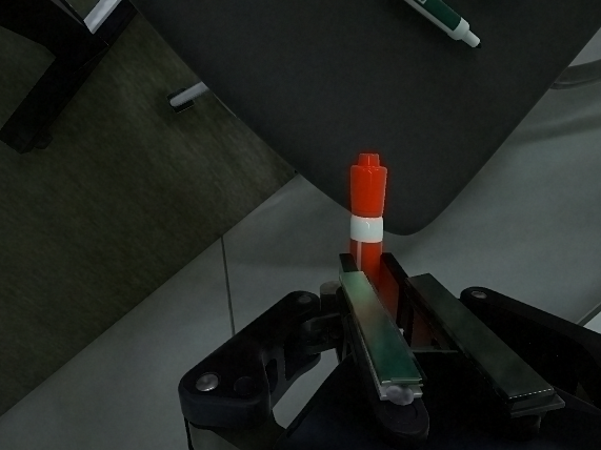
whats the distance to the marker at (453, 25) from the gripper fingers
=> 26.1 centimeters
